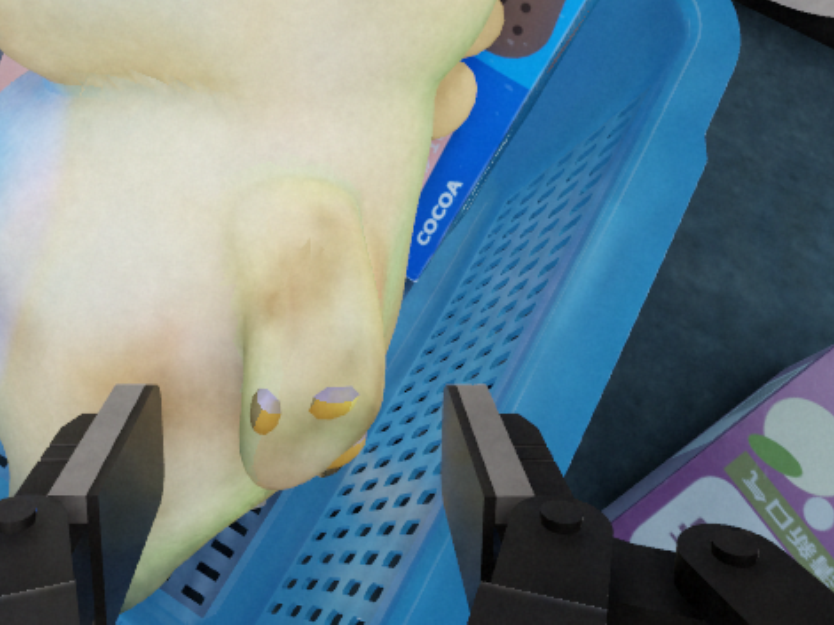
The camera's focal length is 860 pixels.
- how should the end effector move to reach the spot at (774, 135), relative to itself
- 19.2 centimeters right, 2.0 centimeters up and 22.8 centimeters forward in the gripper frame.
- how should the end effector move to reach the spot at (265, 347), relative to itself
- 0.6 centimeters left, 1.5 centimeters up and 0.8 centimeters forward in the gripper frame.
